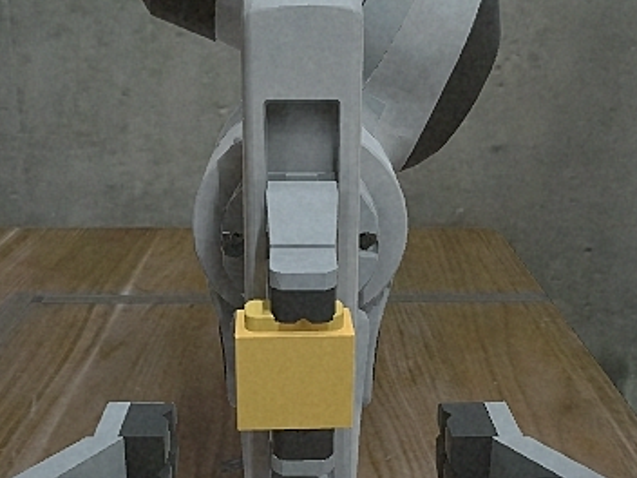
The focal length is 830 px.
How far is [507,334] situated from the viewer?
2.283ft

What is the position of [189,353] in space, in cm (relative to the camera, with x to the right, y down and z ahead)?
(-10.2, 9.0, 65.5)

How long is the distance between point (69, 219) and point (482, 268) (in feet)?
1.58

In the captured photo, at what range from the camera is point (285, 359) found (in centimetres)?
22.2

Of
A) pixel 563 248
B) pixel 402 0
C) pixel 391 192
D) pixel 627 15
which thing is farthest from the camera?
pixel 563 248

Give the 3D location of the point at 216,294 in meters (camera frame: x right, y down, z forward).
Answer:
(-0.043, 0.023, 0.350)

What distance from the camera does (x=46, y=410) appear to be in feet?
1.87

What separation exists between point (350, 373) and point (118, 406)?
0.07 m

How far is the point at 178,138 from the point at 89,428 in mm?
472

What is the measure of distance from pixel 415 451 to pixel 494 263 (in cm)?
37.5

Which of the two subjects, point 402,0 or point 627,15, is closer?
point 402,0

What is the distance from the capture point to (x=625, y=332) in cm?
101.8

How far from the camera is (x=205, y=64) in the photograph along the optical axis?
929 millimetres

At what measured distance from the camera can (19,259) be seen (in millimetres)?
865

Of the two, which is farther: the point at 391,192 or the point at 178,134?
the point at 178,134

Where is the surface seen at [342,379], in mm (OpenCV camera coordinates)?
(7, 38, 225)

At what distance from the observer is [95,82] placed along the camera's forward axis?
93.6 centimetres

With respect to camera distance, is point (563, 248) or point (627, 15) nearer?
point (627, 15)

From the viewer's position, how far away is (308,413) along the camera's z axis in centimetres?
22.8

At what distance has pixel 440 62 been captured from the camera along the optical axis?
0.37m

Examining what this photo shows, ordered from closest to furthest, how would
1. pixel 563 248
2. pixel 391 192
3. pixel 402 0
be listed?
pixel 391 192 < pixel 402 0 < pixel 563 248

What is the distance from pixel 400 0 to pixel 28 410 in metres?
0.38

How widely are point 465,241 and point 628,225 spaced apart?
20.3 centimetres
